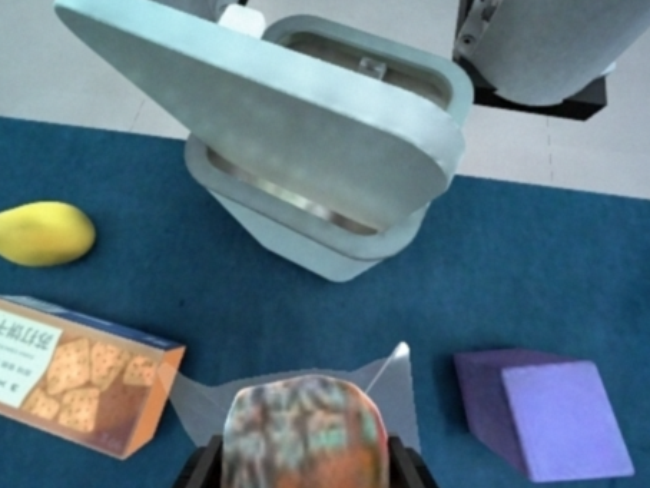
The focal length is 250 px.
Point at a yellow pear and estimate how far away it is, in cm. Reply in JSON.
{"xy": [46, 233], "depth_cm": 25.2}
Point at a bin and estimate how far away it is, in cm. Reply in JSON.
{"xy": [279, 109], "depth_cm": 5.7}
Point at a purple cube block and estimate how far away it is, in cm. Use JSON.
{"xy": [554, 441], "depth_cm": 17.3}
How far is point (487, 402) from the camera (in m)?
0.206
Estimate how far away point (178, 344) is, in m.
0.266
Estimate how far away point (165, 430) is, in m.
0.251
